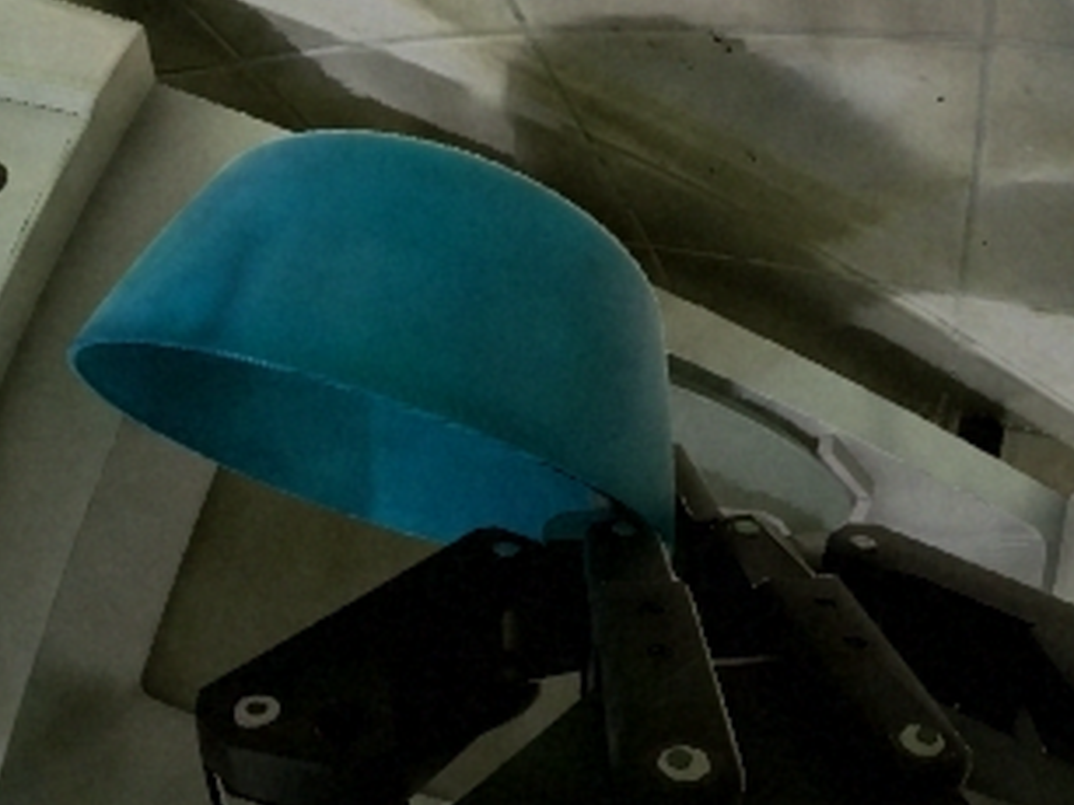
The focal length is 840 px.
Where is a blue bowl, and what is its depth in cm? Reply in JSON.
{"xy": [474, 390], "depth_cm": 10.6}
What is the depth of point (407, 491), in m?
0.214
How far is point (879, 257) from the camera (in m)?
0.234
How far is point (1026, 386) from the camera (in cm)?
26.9
